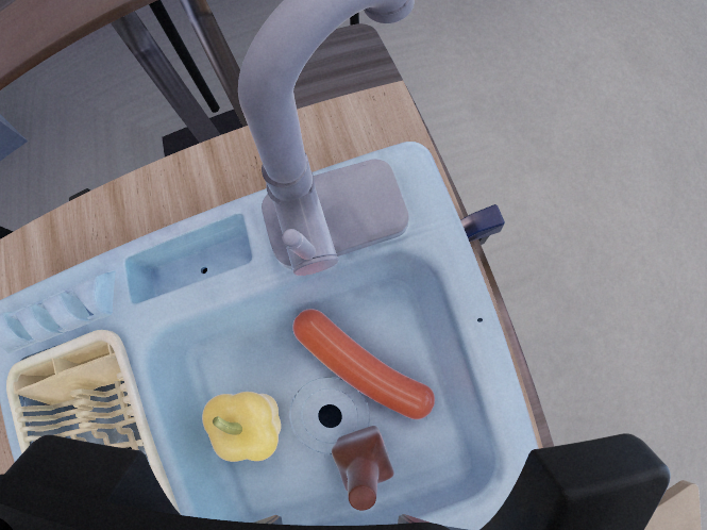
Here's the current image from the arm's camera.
the spot at pixel (554, 508) depth (from camera): 41 mm.
closer to viewer the grey toy faucet knob @ (318, 264) vs the spot at pixel (271, 216): The grey toy faucet knob @ (318, 264).
the brown bottle @ (357, 465) depth estimate: 218 mm.
the yellow bell pepper @ (248, 432) depth from viewpoint: 240 mm.
